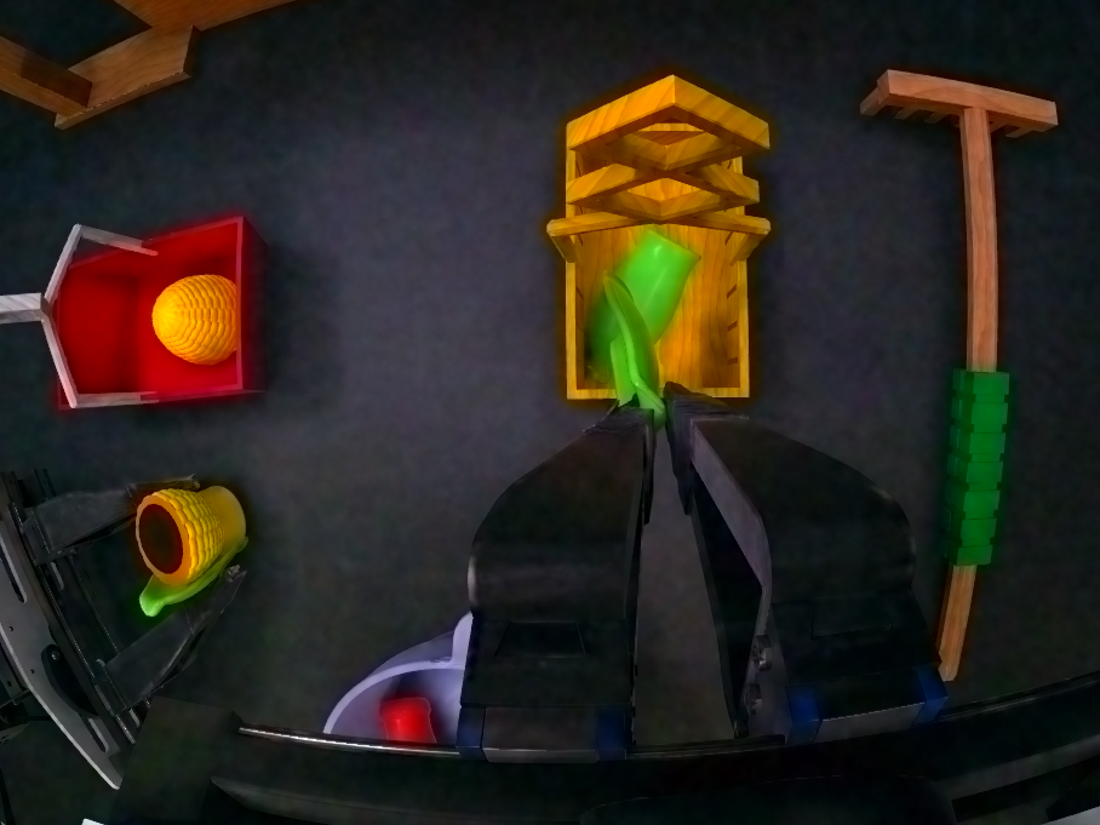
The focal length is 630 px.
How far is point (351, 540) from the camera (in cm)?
23.6
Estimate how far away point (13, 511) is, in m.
0.179
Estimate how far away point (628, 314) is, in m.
0.145
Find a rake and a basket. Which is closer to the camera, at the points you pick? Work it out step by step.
Rake: pixel (974, 477), depth ≈ 20.8 cm
Basket: pixel (681, 176), depth ≈ 11.1 cm
Comparison: 11.1 < 20.8
Closer: basket
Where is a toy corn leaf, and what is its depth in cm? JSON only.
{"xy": [643, 374], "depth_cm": 13.6}
